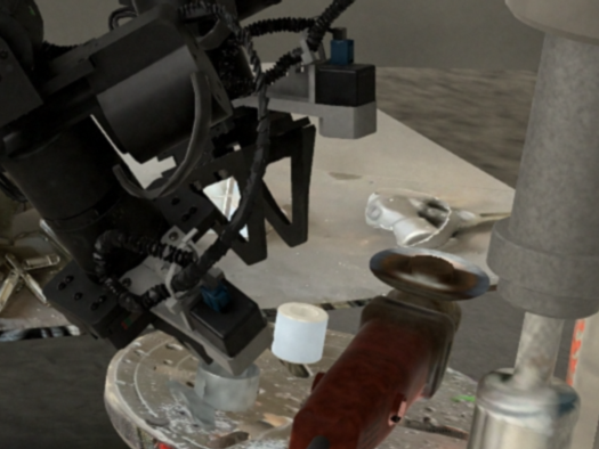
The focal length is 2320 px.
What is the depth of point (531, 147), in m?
1.02
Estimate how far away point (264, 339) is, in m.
1.31
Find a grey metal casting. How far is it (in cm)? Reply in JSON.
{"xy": [403, 209], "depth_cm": 239.6}
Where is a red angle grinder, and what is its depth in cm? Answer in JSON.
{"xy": [331, 441], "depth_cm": 138.8}
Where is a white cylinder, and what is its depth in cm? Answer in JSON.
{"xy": [307, 321], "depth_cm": 155.7}
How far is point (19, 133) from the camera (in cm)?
129.0
